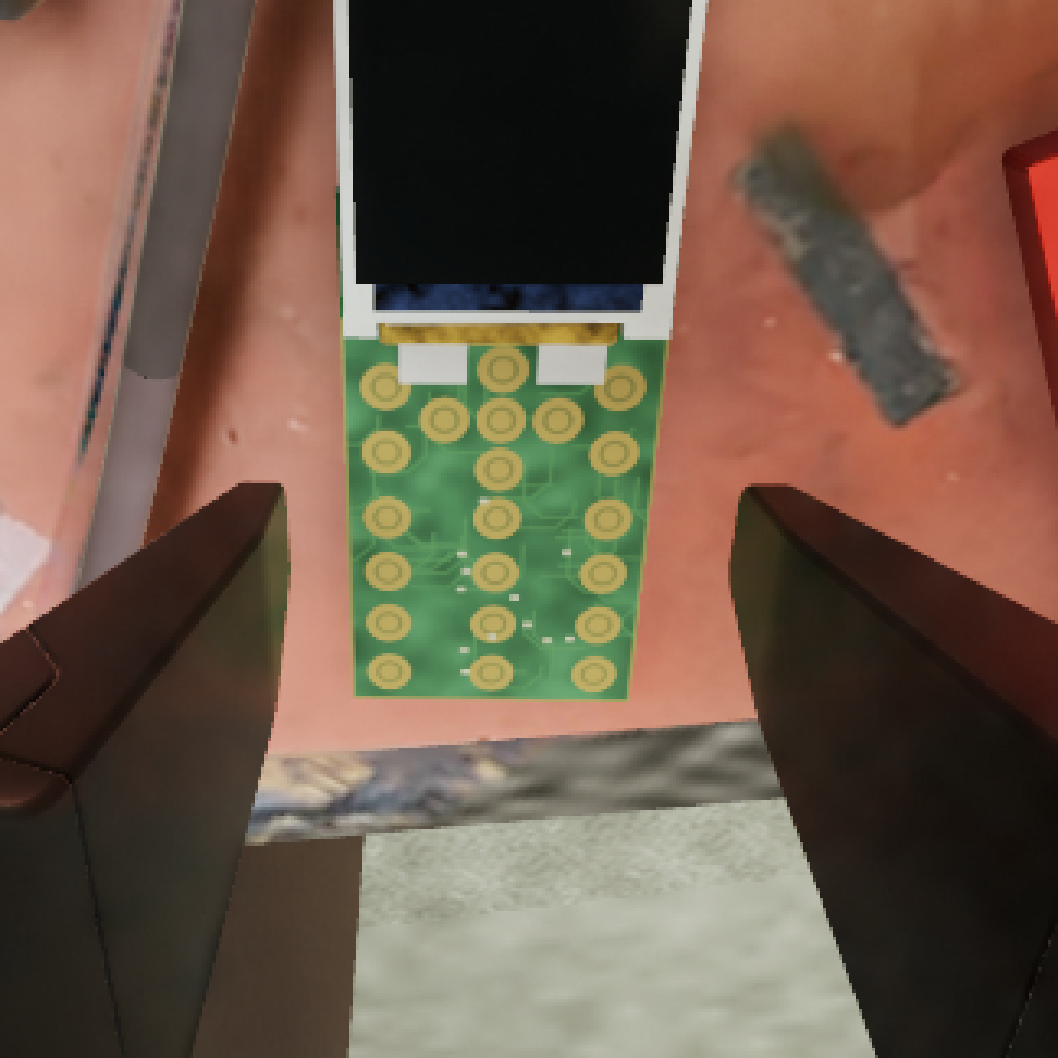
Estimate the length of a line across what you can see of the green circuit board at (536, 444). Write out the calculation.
Actual size ≈ 3.3 cm
Edges: (342, 444), (659, 444)
Apparent size = 659 − 342 = 317 px
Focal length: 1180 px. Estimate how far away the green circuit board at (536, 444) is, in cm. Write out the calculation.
Depth = focal length × actual size / apparent size = 1180 × 3.3 / 317 = 12.3 cm
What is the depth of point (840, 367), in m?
0.121
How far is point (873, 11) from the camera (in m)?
0.105
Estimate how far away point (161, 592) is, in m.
0.081
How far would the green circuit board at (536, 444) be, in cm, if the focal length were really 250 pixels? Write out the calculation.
Depth = focal length × actual size / apparent size = 250 × 3.3 / 317 = 2.6 cm
